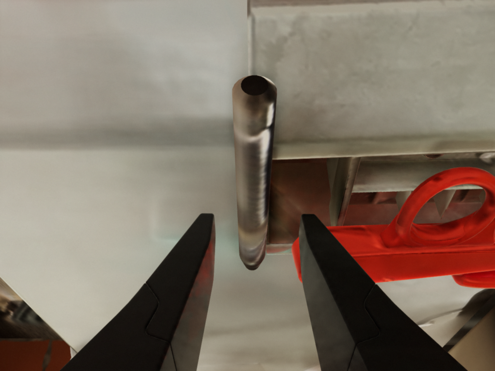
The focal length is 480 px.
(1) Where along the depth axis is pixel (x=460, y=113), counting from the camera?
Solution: It's 5 inches away.
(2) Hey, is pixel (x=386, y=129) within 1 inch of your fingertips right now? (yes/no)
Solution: no
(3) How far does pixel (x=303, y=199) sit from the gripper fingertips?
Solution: Distance is 2 inches.
